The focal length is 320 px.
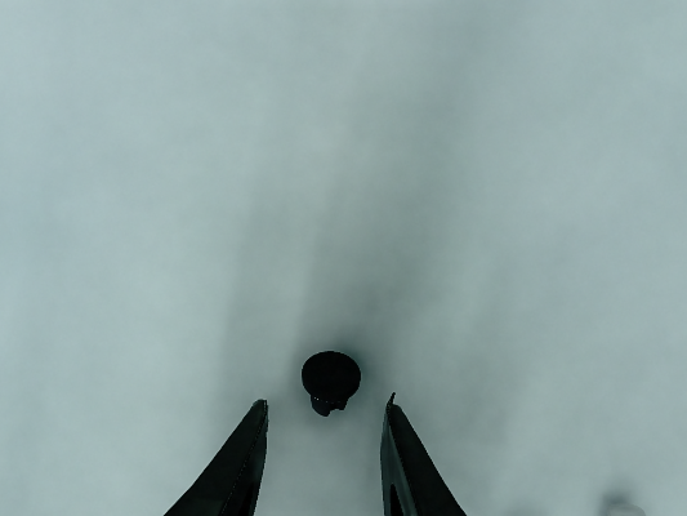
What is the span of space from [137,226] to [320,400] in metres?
0.084

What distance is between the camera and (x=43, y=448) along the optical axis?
11.7cm

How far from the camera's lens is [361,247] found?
109mm

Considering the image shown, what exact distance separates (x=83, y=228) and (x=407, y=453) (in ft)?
0.402

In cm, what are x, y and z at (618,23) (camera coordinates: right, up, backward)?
(8.7, 7.4, -10.1)

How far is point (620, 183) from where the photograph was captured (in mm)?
106

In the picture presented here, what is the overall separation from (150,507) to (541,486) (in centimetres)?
14.6

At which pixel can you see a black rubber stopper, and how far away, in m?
[333, 386], 0.097 m

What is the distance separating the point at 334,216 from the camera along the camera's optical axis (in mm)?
108

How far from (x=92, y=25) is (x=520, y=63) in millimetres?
138

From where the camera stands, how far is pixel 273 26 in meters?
0.102

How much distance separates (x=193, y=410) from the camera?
0.116m

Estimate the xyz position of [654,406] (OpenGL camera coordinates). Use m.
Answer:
(0.111, -0.053, -0.114)

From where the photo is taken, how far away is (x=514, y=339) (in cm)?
11.2

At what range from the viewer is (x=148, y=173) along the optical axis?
0.107m
